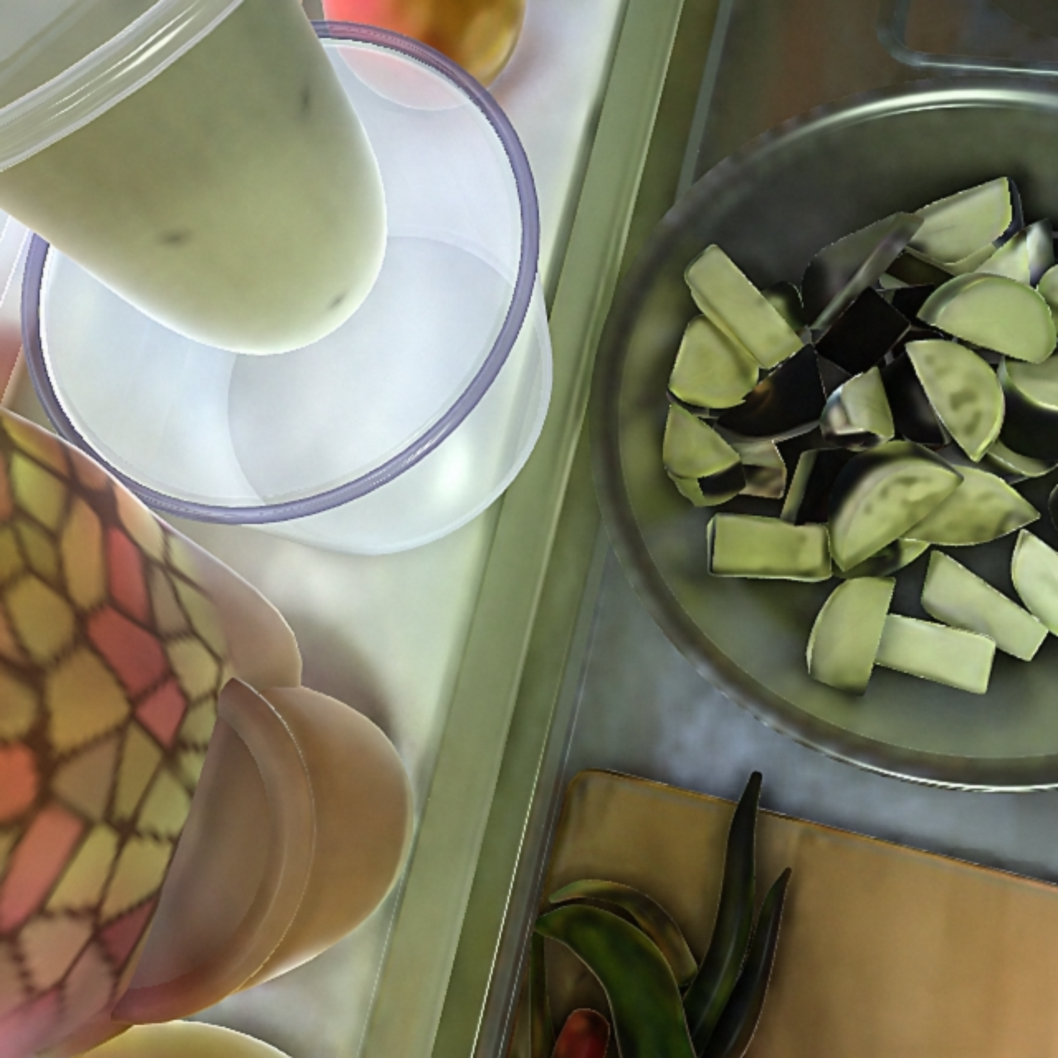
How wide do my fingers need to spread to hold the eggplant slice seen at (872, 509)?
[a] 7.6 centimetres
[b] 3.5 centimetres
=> b
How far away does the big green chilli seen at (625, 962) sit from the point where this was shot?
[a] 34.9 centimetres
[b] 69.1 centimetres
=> a
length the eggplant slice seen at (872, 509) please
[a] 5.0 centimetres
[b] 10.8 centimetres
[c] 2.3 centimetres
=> a
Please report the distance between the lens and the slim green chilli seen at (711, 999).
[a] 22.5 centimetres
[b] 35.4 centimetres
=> b
